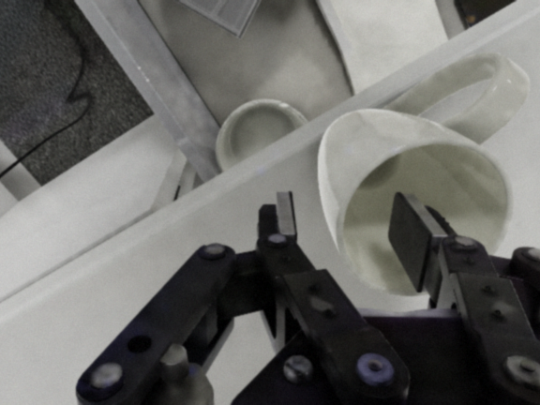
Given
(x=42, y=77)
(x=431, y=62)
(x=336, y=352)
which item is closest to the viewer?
(x=336, y=352)

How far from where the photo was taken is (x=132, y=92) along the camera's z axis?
1095 mm

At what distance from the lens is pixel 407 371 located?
0.07 meters

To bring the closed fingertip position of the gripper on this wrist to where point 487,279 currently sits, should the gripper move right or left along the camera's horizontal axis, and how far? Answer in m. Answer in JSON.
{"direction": "right", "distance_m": 0.023}

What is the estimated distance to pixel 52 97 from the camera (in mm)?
1085

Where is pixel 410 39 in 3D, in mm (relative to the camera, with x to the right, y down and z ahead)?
(136, -158, 410)

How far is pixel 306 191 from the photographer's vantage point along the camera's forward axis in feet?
0.89

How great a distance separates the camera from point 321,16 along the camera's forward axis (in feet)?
1.34

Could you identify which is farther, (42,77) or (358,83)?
(42,77)

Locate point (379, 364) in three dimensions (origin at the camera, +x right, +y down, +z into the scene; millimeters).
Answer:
(18, 27, 71)

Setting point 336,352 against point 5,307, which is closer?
point 336,352

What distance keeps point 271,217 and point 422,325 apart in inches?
2.74

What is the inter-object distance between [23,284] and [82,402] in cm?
33.4

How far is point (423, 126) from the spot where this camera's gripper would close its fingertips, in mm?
47

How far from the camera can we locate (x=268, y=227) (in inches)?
5.62

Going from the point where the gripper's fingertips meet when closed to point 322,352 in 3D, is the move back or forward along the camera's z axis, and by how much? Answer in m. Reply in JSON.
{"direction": "back", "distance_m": 0.094}

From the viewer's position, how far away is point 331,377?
74mm

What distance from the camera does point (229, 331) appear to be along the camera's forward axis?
0.12 metres

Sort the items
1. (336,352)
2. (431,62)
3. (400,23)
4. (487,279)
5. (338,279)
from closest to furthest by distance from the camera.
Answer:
(336,352), (487,279), (431,62), (338,279), (400,23)

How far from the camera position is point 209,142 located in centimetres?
42.0

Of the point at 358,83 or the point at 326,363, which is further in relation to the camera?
the point at 358,83

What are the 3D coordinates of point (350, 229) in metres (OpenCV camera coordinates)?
(0.041, 0.014, 0.216)

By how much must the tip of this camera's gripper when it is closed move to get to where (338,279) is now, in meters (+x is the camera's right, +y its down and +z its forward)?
(0.021, 0.051, 0.129)

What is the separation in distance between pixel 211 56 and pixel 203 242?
0.22m

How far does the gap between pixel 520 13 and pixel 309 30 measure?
209 millimetres

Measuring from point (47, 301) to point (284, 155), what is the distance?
19.9 centimetres

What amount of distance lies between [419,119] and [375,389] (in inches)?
5.37
